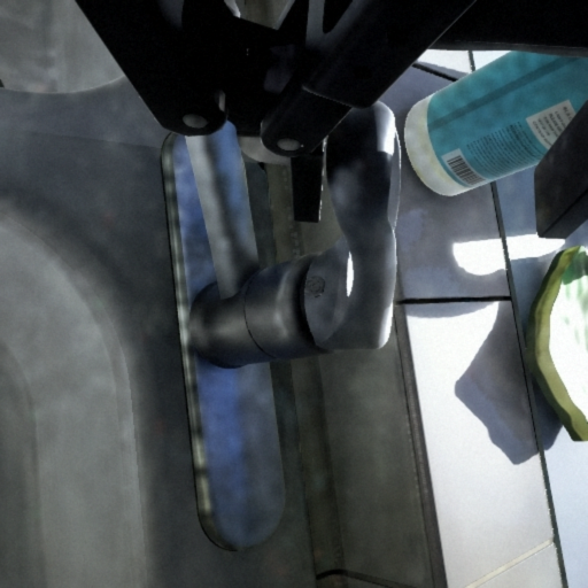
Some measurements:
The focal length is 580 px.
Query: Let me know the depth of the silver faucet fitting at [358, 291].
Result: Somewhere near 7.4 inches.
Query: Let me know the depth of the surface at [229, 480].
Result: Somewhere near 12.6 inches.
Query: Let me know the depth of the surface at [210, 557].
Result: Somewhere near 12.4 inches.
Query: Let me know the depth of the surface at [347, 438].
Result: Somewhere near 14.1 inches.
